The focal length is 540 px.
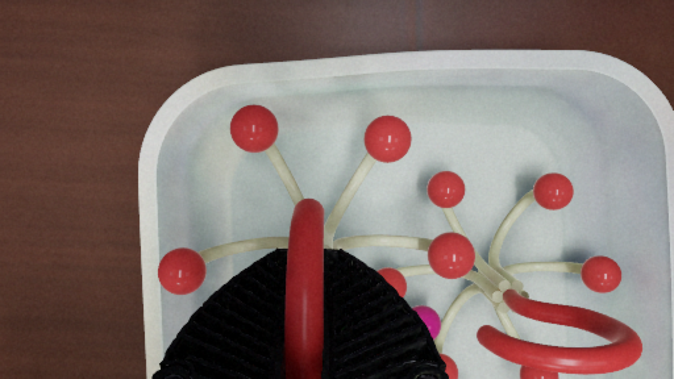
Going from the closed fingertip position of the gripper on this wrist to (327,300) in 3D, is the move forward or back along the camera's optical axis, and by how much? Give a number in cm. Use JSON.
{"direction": "back", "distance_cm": 2.4}

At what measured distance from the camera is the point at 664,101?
0.243m

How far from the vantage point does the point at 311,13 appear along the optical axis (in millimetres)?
305

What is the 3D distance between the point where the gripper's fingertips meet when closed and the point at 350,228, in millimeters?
158

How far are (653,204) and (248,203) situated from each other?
210 mm

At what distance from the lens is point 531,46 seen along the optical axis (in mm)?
306

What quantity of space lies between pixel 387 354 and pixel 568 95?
0.729 ft

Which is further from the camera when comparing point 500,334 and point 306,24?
point 306,24

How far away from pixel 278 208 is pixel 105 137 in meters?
0.108

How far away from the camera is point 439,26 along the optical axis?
0.305 m

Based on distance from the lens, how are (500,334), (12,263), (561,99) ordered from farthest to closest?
(12,263)
(561,99)
(500,334)

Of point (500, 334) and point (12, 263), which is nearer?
point (500, 334)

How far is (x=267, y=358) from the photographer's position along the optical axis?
4.55 inches

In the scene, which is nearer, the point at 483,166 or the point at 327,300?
the point at 327,300

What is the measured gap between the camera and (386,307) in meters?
0.133

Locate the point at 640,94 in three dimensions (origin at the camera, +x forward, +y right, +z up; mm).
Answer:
(243, 137, 43)

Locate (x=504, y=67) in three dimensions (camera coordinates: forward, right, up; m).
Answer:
(0.244, 0.076, 0.055)

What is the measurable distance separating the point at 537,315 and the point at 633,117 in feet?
0.357

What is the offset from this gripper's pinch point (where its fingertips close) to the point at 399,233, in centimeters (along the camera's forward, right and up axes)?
(15.7, 4.4, 0.1)

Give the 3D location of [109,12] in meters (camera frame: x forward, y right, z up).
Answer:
(0.304, -0.129, 0.100)

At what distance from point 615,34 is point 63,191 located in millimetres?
330

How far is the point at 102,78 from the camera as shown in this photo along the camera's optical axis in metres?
0.307

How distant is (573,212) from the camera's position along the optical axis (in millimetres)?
310

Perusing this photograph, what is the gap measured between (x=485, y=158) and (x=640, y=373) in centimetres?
13.7

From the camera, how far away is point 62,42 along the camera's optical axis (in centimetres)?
30.5

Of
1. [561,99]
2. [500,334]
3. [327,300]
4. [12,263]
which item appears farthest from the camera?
[12,263]

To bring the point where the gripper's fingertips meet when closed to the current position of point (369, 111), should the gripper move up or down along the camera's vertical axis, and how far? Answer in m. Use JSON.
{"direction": "up", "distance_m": 0.071}
